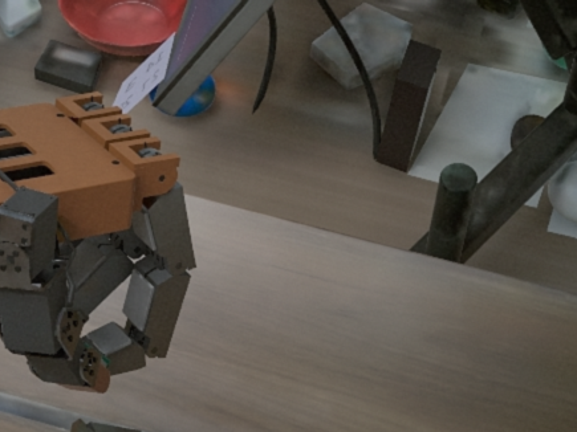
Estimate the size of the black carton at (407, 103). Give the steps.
Physical span: about 14.1 cm
Opposite edges: (391, 167), (424, 43)
Apparent span = sqrt((424 - 391)^2 + (167 - 43)^2) = 128 px
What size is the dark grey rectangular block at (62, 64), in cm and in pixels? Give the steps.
Physical span: about 7.1 cm
Opposite edges: (40, 57), (99, 77)
Apparent span = sqrt((99 - 40)^2 + (77 - 57)^2) = 62 px
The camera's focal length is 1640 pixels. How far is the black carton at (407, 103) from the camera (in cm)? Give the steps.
Distance = focal length * physical span / apparent span = 1640 * 14.1 / 128 = 180.7 cm
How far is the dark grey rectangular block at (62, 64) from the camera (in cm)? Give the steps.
Distance = focal length * physical span / apparent span = 1640 * 7.1 / 62 = 187.8 cm
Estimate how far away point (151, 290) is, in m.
1.052
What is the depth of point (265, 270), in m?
1.460
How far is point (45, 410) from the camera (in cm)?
136.5
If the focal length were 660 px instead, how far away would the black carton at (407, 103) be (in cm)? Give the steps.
Distance = focal length * physical span / apparent span = 660 * 14.1 / 128 = 72.7 cm
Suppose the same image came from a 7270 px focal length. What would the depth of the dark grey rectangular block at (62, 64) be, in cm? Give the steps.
Distance = focal length * physical span / apparent span = 7270 * 7.1 / 62 = 832.5 cm
